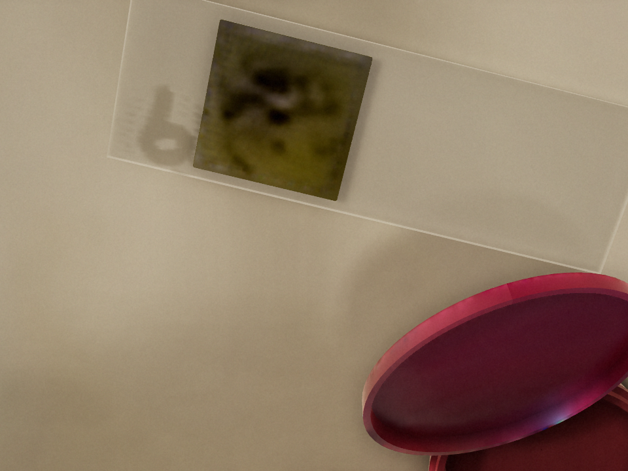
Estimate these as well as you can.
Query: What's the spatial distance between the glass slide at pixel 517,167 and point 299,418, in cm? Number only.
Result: 5
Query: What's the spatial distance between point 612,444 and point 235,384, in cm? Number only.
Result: 6
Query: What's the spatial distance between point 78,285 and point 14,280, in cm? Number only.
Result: 1
